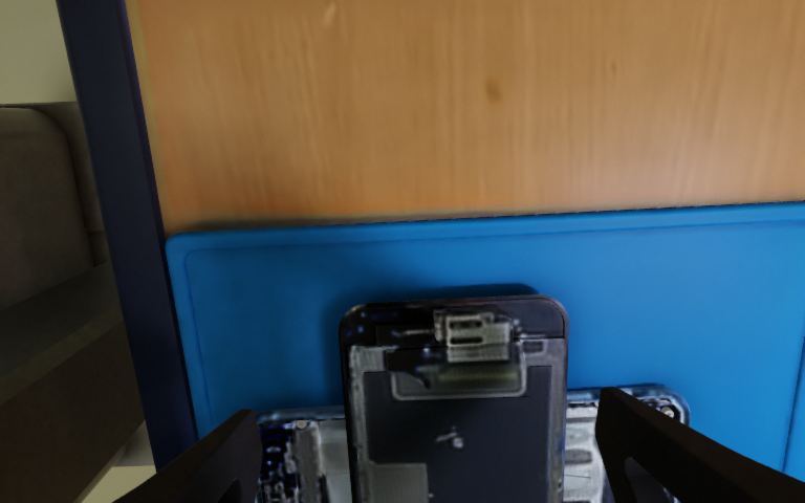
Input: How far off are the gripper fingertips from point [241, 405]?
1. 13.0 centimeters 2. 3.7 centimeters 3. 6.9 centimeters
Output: 3
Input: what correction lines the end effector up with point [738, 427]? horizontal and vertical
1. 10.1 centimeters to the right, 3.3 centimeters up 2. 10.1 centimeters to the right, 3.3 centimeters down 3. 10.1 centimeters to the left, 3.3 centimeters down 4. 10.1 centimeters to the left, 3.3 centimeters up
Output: 2
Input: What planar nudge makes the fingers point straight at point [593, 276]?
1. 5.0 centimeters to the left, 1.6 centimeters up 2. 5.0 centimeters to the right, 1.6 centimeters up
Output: 2
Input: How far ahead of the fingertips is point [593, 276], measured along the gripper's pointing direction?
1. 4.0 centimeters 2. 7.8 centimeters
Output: 1
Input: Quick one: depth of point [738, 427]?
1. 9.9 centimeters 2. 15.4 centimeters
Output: 2
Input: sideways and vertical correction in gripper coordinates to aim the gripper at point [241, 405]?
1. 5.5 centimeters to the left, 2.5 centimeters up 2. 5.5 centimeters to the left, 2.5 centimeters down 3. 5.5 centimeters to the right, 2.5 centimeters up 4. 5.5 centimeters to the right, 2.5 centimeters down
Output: 2
